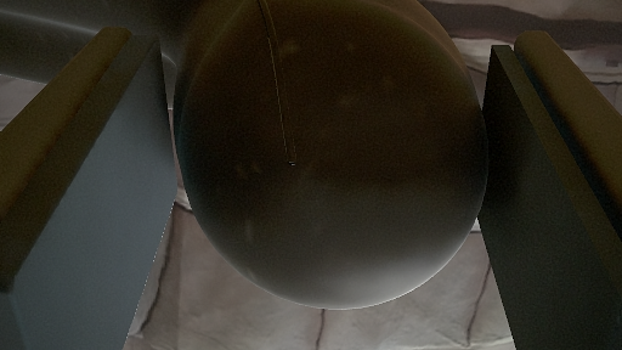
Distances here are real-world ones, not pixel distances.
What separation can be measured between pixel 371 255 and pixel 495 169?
0.022 m

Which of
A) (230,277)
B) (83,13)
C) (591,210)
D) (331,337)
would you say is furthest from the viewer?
(331,337)

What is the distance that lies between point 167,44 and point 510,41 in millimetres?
695

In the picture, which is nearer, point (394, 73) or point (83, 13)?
point (394, 73)

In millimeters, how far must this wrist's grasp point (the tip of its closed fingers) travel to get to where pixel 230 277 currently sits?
595

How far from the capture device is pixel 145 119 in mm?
73

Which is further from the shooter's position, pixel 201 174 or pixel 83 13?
pixel 83 13

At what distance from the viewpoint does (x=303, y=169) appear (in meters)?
0.057

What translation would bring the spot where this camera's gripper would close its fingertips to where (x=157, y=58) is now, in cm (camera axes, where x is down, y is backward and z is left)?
(-0.6, 0.6, 1.9)

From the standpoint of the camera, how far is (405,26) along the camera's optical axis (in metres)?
0.066

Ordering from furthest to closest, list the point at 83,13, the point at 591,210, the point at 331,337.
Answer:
1. the point at 331,337
2. the point at 83,13
3. the point at 591,210

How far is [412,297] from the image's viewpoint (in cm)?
74.7

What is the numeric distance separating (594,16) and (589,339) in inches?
32.57

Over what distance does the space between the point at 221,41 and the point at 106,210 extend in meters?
0.020

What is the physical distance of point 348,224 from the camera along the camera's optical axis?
5.9cm

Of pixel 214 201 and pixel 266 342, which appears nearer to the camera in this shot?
pixel 214 201

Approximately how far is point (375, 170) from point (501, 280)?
2.2 cm

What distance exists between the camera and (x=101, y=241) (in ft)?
0.196

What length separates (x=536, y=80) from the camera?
70mm

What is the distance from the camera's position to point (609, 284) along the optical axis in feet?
0.145

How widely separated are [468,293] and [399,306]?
80 millimetres

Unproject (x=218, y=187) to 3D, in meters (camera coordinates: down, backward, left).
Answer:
(0.001, -0.063, 0.008)

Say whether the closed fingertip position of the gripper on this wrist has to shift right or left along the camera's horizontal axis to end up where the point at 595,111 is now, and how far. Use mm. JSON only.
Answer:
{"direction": "right", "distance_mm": 23}

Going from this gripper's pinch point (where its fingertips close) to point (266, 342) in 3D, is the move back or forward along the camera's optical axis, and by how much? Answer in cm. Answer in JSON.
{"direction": "forward", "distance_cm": 60.3}

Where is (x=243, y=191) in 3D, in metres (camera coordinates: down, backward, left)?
(0.001, -0.061, 0.006)

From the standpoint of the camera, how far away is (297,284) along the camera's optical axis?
6.5cm

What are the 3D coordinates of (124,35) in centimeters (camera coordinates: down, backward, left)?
(-1.5, -7.7, 2.1)
